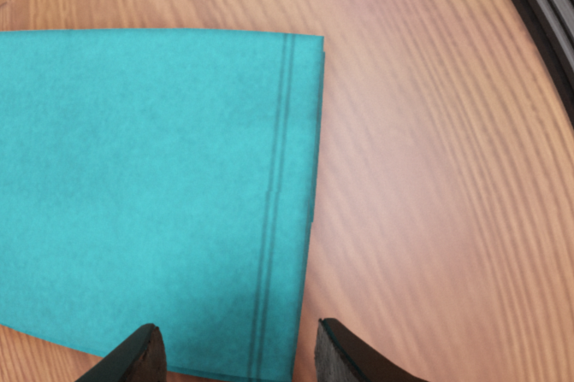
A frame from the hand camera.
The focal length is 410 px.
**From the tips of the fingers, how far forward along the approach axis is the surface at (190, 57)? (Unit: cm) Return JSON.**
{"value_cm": 13.1}

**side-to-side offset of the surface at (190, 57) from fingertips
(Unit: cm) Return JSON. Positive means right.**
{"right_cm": -2.1}

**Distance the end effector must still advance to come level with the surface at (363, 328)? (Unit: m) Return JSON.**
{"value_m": 0.066}

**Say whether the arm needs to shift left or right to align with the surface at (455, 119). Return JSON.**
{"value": "right"}

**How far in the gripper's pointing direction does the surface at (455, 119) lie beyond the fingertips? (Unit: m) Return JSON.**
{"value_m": 0.109}

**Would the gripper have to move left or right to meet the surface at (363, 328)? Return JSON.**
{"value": "right"}

